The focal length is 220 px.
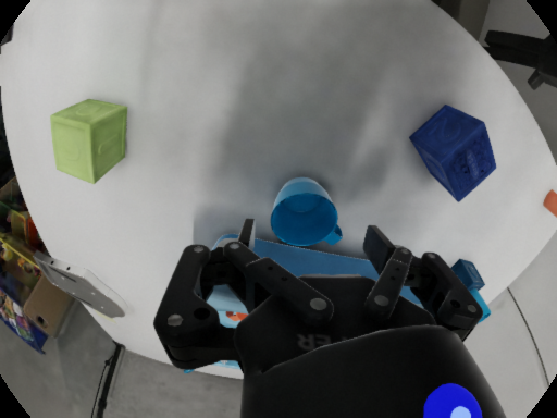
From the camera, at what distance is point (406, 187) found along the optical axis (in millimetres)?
205

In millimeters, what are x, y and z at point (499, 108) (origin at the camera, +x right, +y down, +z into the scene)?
(241, -109, 138)

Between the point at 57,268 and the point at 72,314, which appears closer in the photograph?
the point at 57,268

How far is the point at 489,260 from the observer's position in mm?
294

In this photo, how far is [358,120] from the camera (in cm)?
16.7

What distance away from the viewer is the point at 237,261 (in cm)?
10.2

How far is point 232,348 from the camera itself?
2.56 inches

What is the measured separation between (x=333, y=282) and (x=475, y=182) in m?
0.161

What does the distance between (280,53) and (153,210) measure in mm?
204

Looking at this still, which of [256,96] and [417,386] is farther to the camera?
[256,96]

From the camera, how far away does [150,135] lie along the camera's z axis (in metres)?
0.174

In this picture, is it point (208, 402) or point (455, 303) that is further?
point (208, 402)

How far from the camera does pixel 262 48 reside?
135 millimetres

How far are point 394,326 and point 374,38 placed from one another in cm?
18.6

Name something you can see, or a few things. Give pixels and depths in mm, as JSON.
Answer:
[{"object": "blue building block", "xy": [467, 160], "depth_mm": 126}, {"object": "light green building block", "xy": [93, 139], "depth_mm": 122}, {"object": "blue mug", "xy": [313, 221], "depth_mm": 210}]

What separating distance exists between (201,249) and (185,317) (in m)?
0.045

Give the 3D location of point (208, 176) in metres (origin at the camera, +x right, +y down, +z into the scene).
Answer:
(-0.066, -0.030, 0.201)

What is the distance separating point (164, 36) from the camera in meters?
0.122
